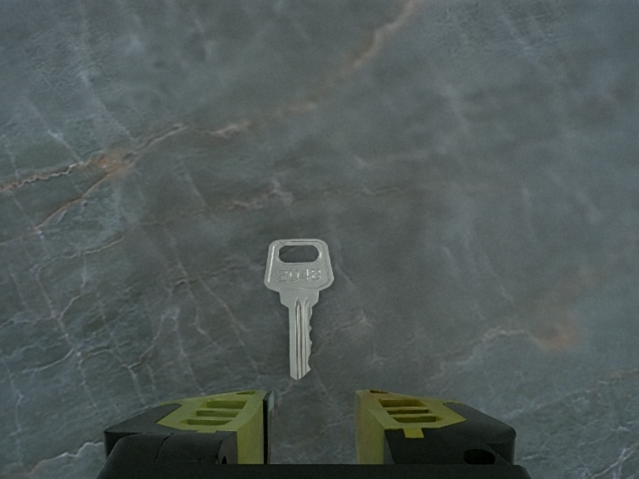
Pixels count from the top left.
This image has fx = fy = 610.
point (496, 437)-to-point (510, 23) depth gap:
116 mm
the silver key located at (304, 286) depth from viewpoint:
221 mm
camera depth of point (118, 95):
213 mm
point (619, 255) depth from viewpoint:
241 mm
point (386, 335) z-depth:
228 mm
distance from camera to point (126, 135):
214 mm
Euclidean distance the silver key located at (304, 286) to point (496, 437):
114 mm
